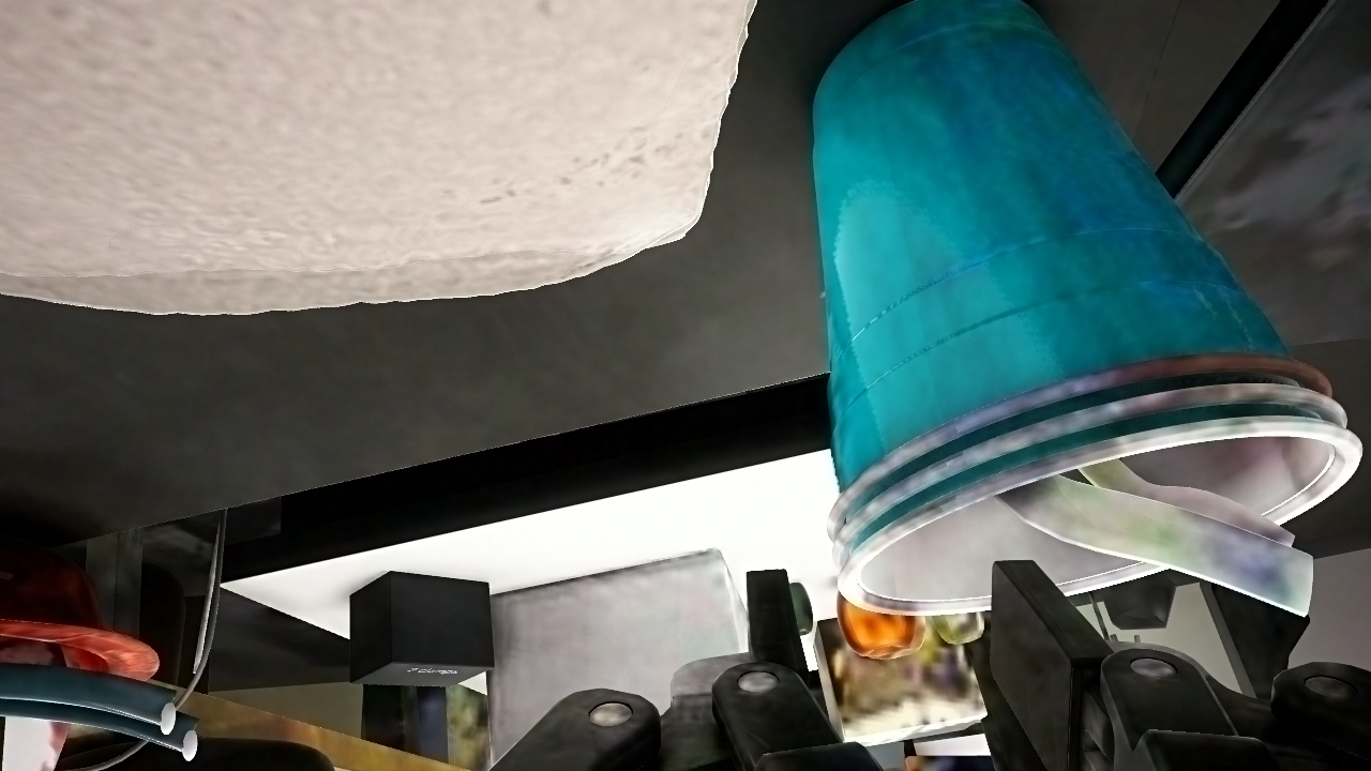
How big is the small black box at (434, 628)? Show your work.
Physical span ≈ 11.2 cm
Edges: (349, 628), (491, 628)
Span in the image = 491 - 349 = 142 px
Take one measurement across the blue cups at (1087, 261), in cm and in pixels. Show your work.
Physical span ≈ 11.3 cm
Edges: (1087, 78), (1087, 590)
Span in the image = 590 - 78 = 512 px
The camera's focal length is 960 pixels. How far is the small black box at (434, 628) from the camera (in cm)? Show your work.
Depth = focal length × physical span / span in the image = 960 × 11.2 / 142 = 75.7 cm
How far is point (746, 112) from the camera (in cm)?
24.7
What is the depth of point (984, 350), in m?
0.161
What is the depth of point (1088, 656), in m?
0.130
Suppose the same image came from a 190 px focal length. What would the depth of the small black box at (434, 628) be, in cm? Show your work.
Depth = focal length × physical span / span in the image = 190 × 11.2 / 142 = 15.0 cm
